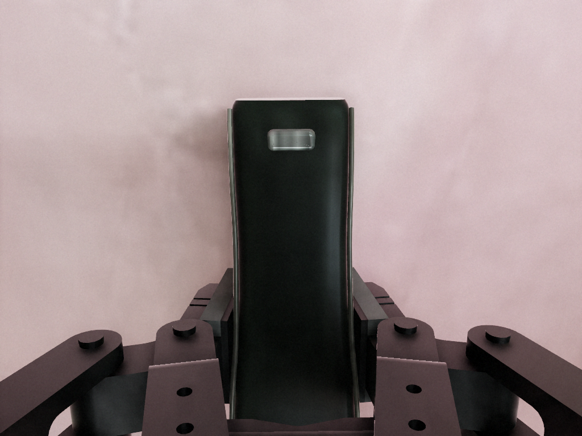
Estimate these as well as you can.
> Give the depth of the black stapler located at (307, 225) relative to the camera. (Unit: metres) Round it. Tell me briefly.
0.12 m, roughly.
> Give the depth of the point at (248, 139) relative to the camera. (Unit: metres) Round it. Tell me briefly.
0.12 m, roughly.
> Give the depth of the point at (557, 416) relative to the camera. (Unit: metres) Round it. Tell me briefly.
0.09 m, roughly.
